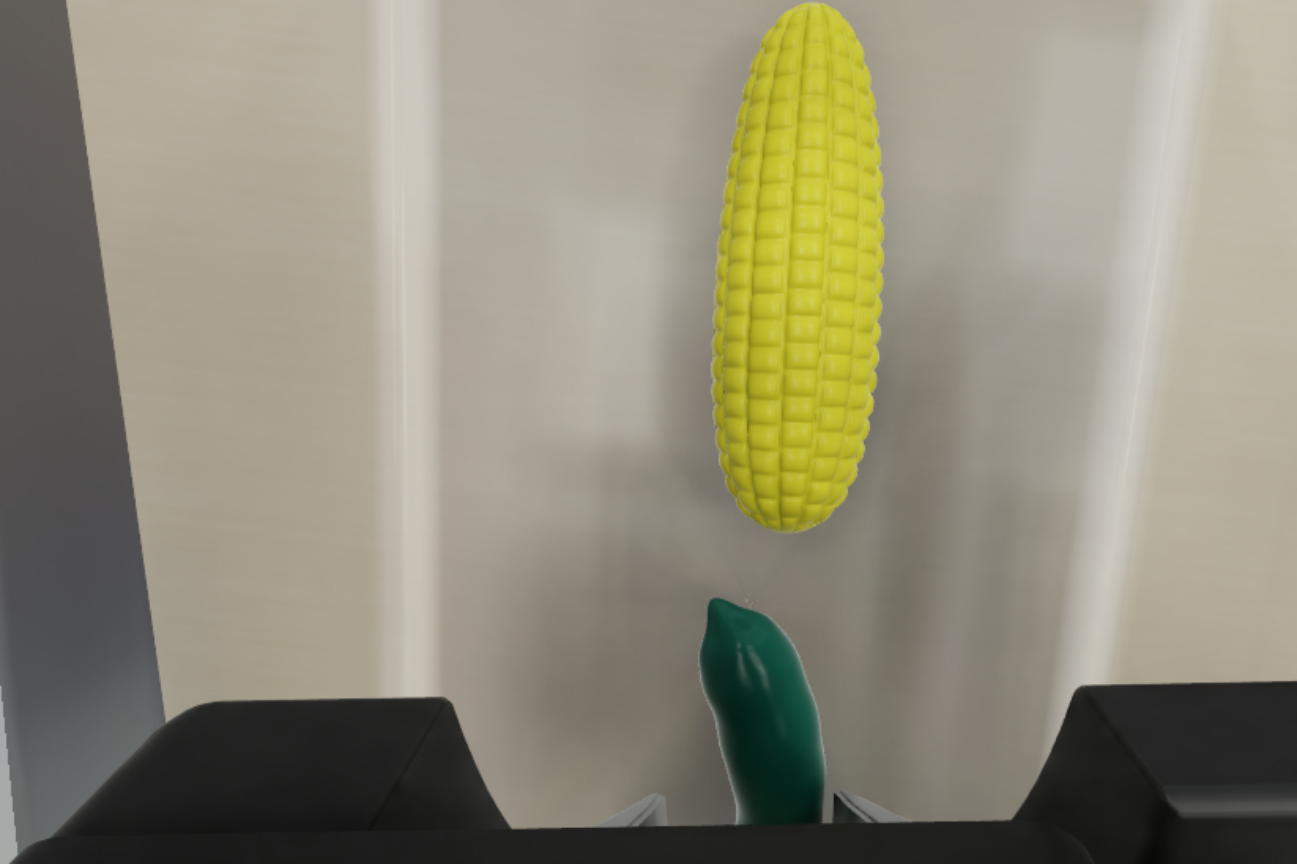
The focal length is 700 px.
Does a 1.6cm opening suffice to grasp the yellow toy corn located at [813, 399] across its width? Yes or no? No.
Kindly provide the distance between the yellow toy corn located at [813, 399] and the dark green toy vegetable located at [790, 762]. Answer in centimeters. Around 7.2cm.
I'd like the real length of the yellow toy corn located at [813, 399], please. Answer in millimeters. Probably 89mm.
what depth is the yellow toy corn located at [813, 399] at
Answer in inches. The camera is 4.6in from the yellow toy corn located at [813, 399].
